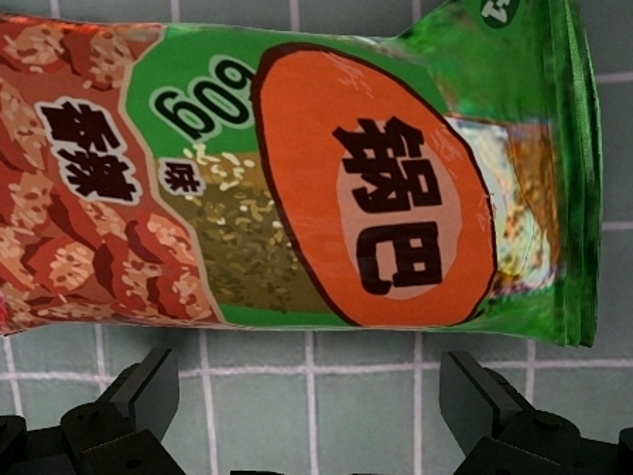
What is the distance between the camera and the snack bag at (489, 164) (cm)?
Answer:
11.0 cm.
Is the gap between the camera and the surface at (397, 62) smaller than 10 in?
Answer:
Yes.
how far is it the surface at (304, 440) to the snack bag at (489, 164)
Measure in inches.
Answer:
4.6 in.
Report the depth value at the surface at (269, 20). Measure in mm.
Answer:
139 mm.
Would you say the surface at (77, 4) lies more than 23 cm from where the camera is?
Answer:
No.
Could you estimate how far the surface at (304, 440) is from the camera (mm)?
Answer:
161 mm.
